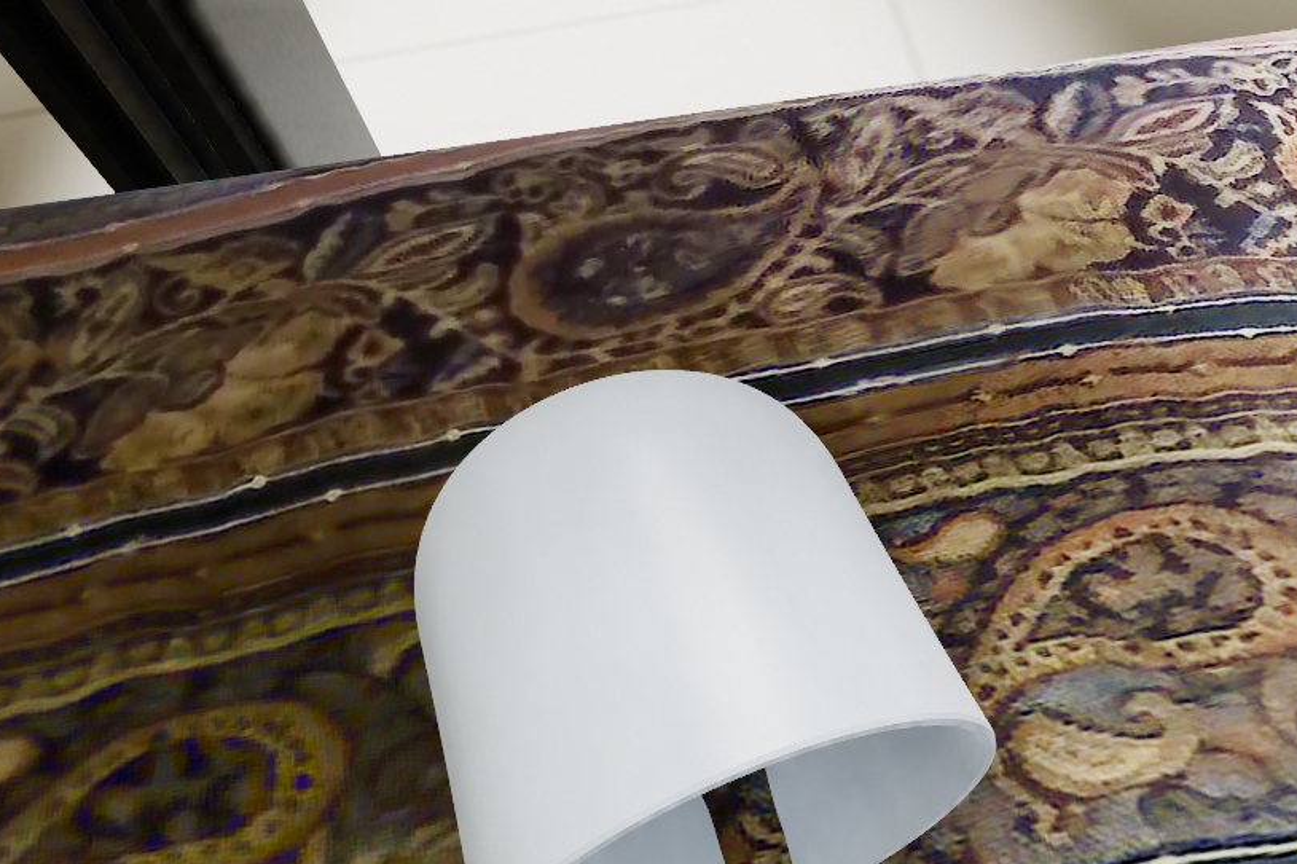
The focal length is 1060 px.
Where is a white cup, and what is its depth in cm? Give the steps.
Location: (614, 539)
Edge pixels: (431, 696), (915, 601)
Size in pixels = sqrt((915 - 431)^2 + (696 - 601)^2) = 493 px
Actual size ≈ 6.3 cm
Distance from the camera = focal length * actual size / size in pixels = 1060 * 6.3 / 493 = 13.5 cm
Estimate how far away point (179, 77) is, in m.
0.506
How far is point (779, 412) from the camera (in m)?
0.154
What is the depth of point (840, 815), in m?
0.171
